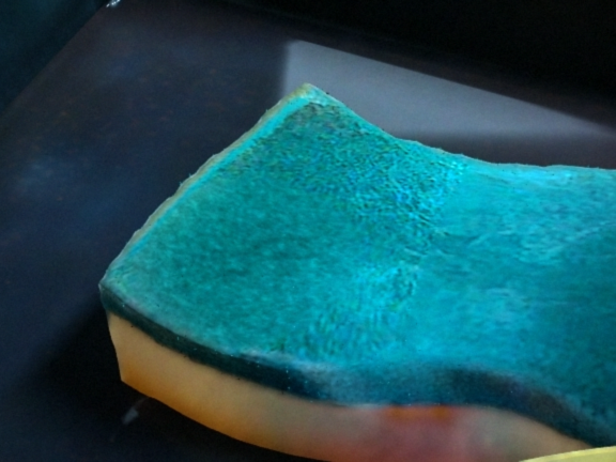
Could you check which is nearer to the camera, the spot at (355, 255) or the spot at (400, 80)?
Answer:
The nearer one is the spot at (355, 255).
What's the depth to the spot at (65, 347)?
Answer:
That's 58.0 centimeters.
In this picture, how far from the camera is the spot at (403, 400)?
Answer:
It's roughly 53.7 centimeters from the lens.
Using depth, how far is the spot at (65, 347) from the spot at (92, 399)?
Answer:
Estimated: 1.6 centimeters.
